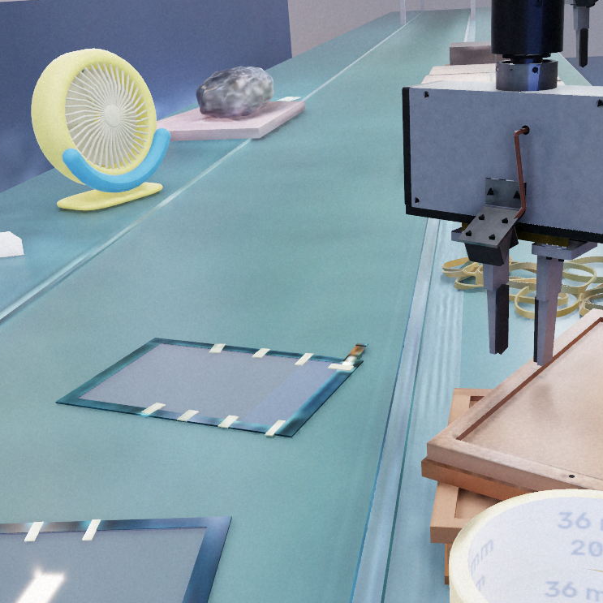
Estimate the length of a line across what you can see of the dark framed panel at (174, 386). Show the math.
Physical size ≈ 22.2 cm
Edges: (82, 384), (336, 390)
Size in the image = √((336 − 82)² + (390 − 384)²) = 254 px
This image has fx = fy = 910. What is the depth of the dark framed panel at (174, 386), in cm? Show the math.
Depth = focal length × physical size ÷ size in the image = 910 × 22.2 ÷ 254 = 79.5 cm
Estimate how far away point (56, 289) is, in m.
1.04
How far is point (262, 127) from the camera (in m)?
1.97
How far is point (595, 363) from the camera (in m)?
0.62
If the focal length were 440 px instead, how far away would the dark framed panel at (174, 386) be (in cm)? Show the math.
Depth = focal length × physical size ÷ size in the image = 440 × 22.2 ÷ 254 = 38.5 cm
